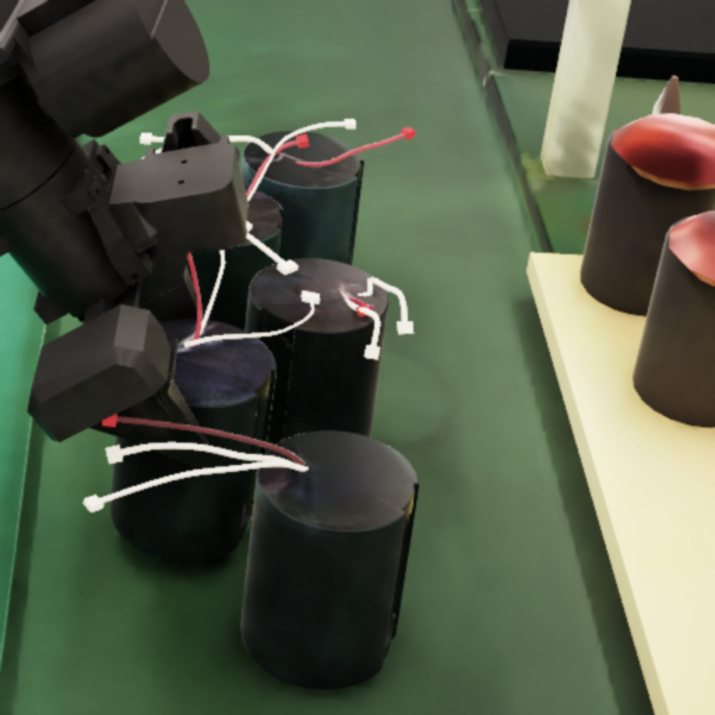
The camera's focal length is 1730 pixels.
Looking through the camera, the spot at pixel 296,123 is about 4.3 feet away.
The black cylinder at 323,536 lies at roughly 2.5 feet from the camera.
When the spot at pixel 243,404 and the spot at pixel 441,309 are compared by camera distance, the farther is the spot at pixel 441,309.
